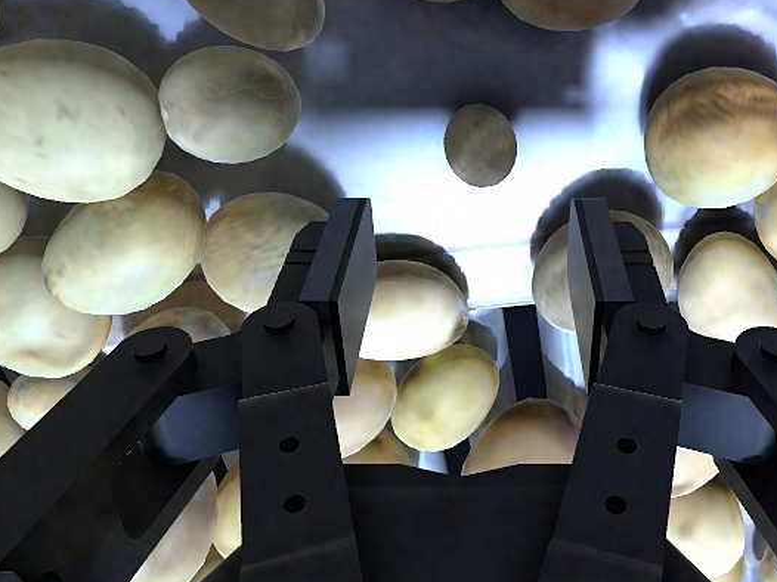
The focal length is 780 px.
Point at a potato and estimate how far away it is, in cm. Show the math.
Position in the image: (474, 130)
Edges: (480, 103), (480, 187)
Span in pixels = 187 − 103 = 84 px
Physical span ≈ 2.3 cm
Depth = focal length × physical span / span in pixels = 780 × 2.3 / 84 = 21.4 cm
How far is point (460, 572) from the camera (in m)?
0.088
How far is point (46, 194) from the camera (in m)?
0.184
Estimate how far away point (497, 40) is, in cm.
20.6
